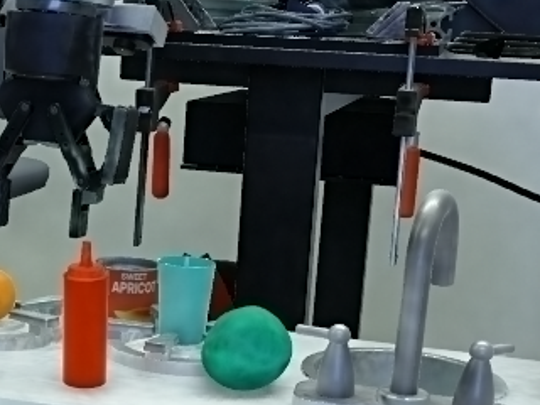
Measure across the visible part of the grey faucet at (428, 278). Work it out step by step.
Actual size ≈ 14.9 cm
Endpoints: (415, 394), (439, 189)
Size in the image = √((439 - 415)² + (394 - 189)²) = 206 px
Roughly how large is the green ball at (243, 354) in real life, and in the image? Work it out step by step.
Actual size ≈ 6.8 cm
Endpoints: (221, 386), (273, 314)
Size in the image = √((273 - 221)² + (386 - 314)²) = 89 px
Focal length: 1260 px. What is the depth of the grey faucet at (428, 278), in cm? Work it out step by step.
Distance = focal length · actual size / size in the image = 1260 · 14.9 / 206 = 91.1 cm
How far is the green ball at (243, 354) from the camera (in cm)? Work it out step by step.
Distance = focal length · actual size / size in the image = 1260 · 6.8 / 89 = 96.3 cm
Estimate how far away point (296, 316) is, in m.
1.391
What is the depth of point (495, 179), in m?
1.711
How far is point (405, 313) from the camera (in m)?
0.897
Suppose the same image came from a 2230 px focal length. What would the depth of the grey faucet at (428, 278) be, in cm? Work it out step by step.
Distance = focal length · actual size / size in the image = 2230 · 14.9 / 206 = 161.3 cm
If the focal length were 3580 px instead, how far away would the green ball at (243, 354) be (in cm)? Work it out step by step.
Distance = focal length · actual size / size in the image = 3580 · 6.8 / 89 = 273.5 cm
